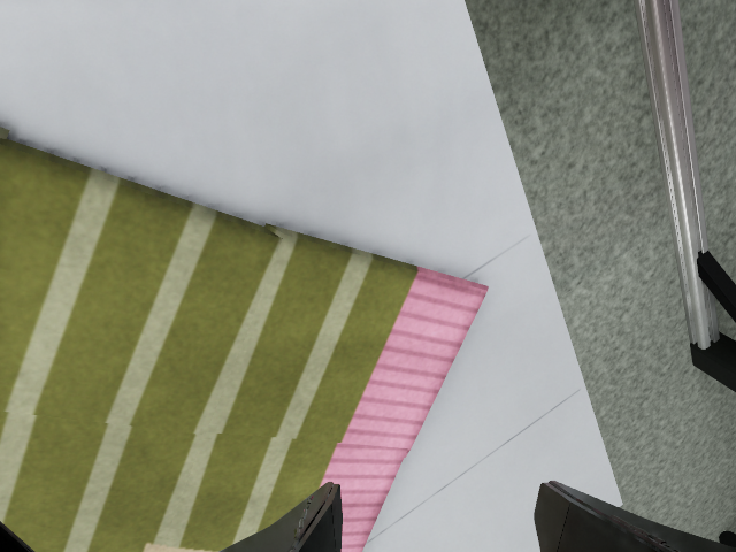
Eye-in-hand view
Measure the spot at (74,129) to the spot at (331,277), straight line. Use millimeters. 80 mm
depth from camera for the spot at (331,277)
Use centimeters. 18.7 cm
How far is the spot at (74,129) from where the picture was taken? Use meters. 0.148 m
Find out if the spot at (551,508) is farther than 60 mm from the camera yes
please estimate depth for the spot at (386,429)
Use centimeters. 22.3 cm
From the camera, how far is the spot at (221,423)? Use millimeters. 193 mm
